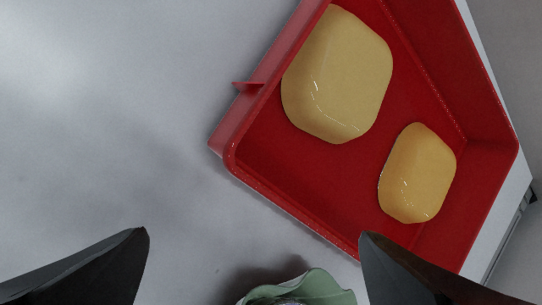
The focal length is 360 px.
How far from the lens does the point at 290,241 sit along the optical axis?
42.7 cm

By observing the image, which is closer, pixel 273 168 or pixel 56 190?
pixel 56 190

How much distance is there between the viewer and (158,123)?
1.020 feet

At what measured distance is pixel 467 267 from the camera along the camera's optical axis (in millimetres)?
714

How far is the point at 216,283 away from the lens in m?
0.38

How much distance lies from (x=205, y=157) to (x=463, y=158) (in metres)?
0.46

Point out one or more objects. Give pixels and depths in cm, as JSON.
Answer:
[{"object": "yellow dish", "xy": [421, 188], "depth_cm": 49.2}]

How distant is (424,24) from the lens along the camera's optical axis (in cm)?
43.2

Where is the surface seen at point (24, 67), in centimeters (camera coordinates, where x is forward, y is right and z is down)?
(25.0, -17.3, -6.0)

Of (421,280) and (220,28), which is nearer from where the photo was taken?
(421,280)

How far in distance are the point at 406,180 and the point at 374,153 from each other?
5.5 centimetres

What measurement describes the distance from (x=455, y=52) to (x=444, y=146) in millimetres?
131

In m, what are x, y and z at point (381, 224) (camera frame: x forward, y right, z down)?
(0.517, 0.160, 0.105)

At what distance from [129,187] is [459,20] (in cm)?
39.1

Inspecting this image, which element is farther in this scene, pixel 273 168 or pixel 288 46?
pixel 273 168

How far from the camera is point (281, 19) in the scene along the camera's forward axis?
361 millimetres

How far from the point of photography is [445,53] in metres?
0.46

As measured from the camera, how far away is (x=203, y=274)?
366 mm
